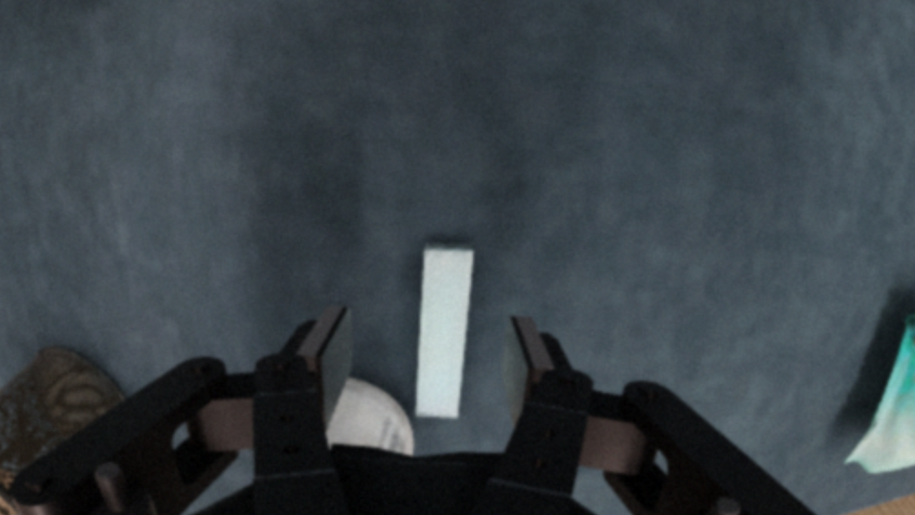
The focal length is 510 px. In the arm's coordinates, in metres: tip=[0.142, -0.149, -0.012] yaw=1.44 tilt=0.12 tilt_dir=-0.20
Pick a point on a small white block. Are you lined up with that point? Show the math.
Small white block: pixel (437, 324)
Where the gripper would land: (433, 284)
Error right in the picture ≈ 0.002 m
Error up in the picture ≈ -0.018 m
Picture right, in the arm's axes = (cos(yaw), sin(yaw)) = (cos(1.44), sin(1.44)) = (0.130, 0.991)
Picture up, in the arm's axes = (-sin(yaw), cos(yaw)) = (-0.991, 0.130)
Move = error right · picture right + error up · picture up = 0.002 · (0.130, 0.991) + (-0.018) · (-0.991, 0.130) = (0.018, 0.000) m
New position = tip + move = (0.142, -0.149) + (0.018, 0.000) = (0.160, -0.149) m
Distance to move = √(0.018² + 0.000²) = 0.018 m
Lined up (within 0.02 m)? 0.018 < 0.02, so yes
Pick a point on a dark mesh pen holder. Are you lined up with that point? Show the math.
Dark mesh pen holder: pixel (70, 397)
Where the gripper would land: (433, 284)
Error right in the picture ≈ -0.210 m
Error up in the picture ≈ -0.091 m
Picture right, in the arm's axes = (cos(yaw), sin(yaw)) = (cos(1.44), sin(1.44)) = (0.130, 0.991)
Picture up, in the arm's axes = (-sin(yaw), cos(yaw)) = (-0.991, 0.130)
Move = error right · picture right + error up · picture up = -0.210 · (0.130, 0.991) + (-0.091) · (-0.991, 0.130) = (0.063, -0.220) m
New position = tip + move = (0.142, -0.149) + (0.063, -0.220) = (0.205, -0.369) m
Distance to move = √(0.063² + (-0.220)²) = 0.229 m
Lined up (within 0.02 m)? 0.229 ≥ 0.02, so no
